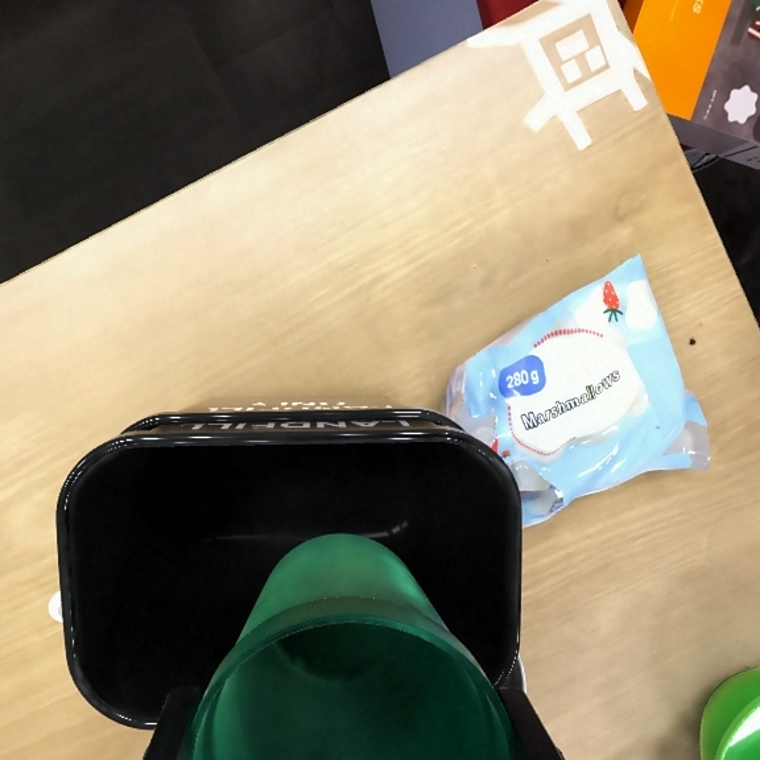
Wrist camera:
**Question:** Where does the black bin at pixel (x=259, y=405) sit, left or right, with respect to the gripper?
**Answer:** Left.

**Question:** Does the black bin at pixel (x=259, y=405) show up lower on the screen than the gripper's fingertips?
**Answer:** No.

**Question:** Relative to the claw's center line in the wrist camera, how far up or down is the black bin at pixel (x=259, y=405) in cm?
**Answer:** Up 5.2 centimetres.

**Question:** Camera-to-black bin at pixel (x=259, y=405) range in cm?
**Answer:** 36.4 centimetres.

